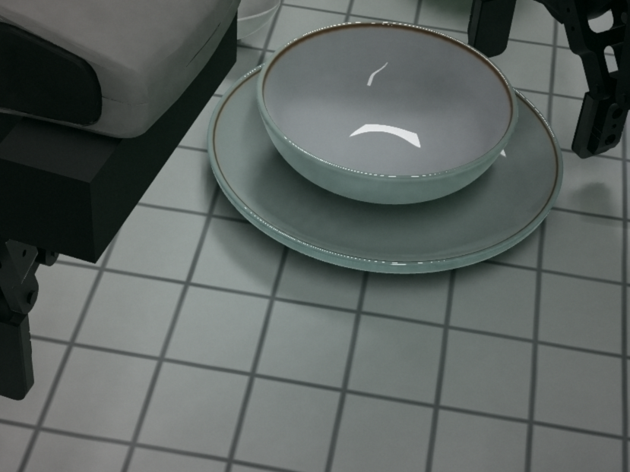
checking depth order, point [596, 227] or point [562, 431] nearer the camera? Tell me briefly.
Point [562, 431].
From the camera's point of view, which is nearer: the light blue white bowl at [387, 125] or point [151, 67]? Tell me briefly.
Point [151, 67], by the look of it.
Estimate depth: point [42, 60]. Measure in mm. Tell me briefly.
About 316 millimetres.
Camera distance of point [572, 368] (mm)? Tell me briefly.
I'd estimate 617 millimetres.
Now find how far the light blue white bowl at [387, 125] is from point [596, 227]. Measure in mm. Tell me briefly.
It comes to 115 millimetres.
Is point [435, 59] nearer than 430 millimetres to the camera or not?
no
